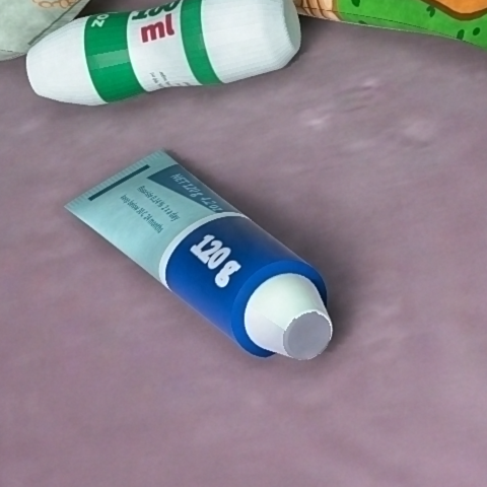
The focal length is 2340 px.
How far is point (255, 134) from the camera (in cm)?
94.6
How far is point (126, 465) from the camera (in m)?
0.779
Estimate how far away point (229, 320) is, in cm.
79.8
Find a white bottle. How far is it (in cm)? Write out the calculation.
Pixel: (126, 45)
Opposite edges: (39, 66), (299, 22)
Size in pixels = sqrt((299 - 39)**2 + (66 - 22)**2) = 264 px
Physical size ~ 11.2 cm
Distance = focal length * physical size / size in pixels = 2340 * 11.2 / 264 = 99.3 cm
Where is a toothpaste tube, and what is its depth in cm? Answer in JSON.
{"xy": [155, 199], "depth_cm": 89.3}
